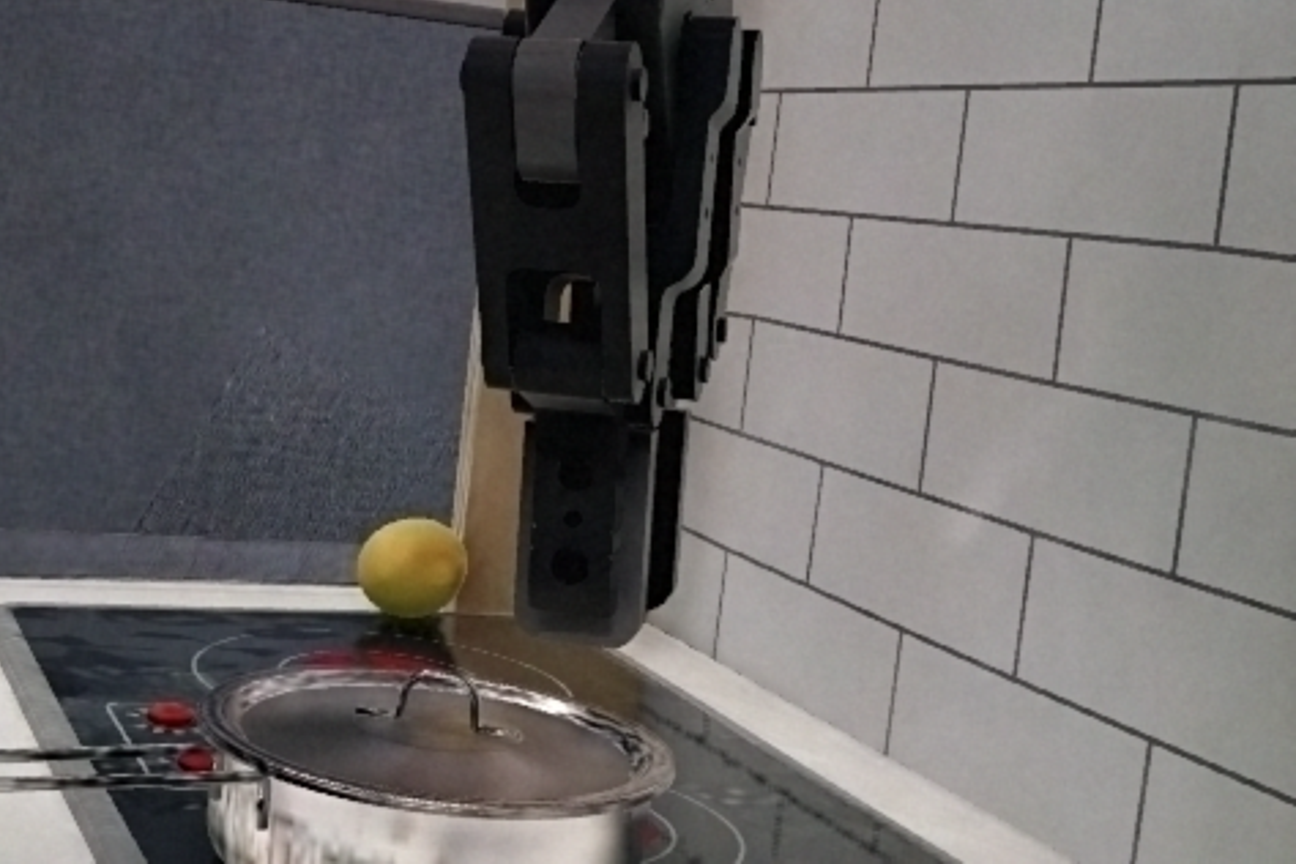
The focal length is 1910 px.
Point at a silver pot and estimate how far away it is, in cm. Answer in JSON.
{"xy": [318, 829], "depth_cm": 35.3}
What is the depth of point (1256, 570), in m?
0.413
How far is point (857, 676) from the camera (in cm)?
55.0
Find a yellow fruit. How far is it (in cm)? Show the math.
Location: (419, 583)
Edges: (358, 568), (467, 568)
Span in pixels = 467 − 358 = 109 px
Actual span ≈ 3.5 cm
Depth = focal length × actual span ÷ span in pixels = 1910 × 3.5 ÷ 109 = 61.3 cm
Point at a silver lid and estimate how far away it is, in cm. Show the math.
Location: (310, 706)
Edges: (200, 708), (674, 767)
Span in pixels = √((674 − 200)² + (767 − 708)²) = 478 px
Actual span ≈ 9.6 cm
Depth = focal length × actual span ÷ span in pixels = 1910 × 9.6 ÷ 478 = 38.4 cm
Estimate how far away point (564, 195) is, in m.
0.288
